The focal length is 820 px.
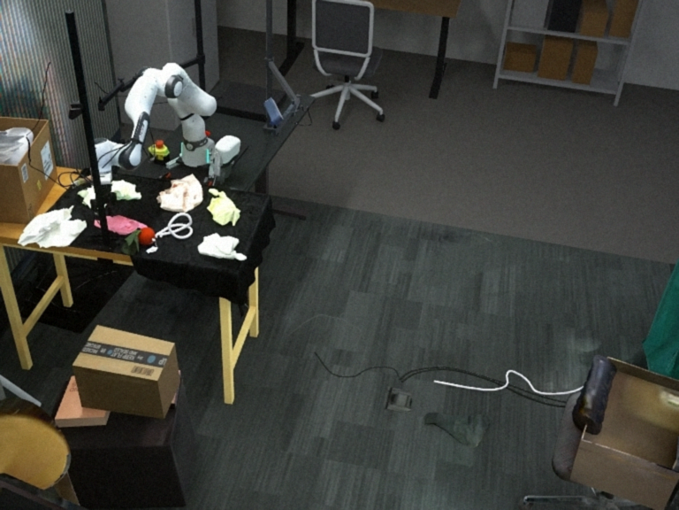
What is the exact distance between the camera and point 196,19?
14.130ft

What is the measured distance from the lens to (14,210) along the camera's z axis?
3.618 meters

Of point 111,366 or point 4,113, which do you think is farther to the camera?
point 4,113

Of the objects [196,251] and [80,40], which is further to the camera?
[80,40]

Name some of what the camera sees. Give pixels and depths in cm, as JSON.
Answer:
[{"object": "closed cardboard box", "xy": [103, 367], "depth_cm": 311.0}, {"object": "peach cloth", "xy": [181, 198], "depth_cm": 377.7}]

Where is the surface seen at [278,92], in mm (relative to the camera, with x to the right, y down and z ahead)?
(-365, -963, 4864)

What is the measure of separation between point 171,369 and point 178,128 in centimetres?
177.5

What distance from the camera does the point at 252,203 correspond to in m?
3.883

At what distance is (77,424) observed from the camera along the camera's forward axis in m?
3.260

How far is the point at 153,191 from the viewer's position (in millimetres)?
3910

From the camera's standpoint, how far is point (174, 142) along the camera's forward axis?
4439 mm

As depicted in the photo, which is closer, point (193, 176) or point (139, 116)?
point (139, 116)

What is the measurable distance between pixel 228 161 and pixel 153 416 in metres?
1.374

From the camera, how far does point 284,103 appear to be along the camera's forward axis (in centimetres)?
486.8

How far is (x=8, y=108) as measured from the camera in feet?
13.981

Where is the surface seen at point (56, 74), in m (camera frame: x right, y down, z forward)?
(-1.642, -1.042, 4.747)

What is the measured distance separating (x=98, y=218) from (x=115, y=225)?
106 mm

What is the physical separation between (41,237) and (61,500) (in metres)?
1.454
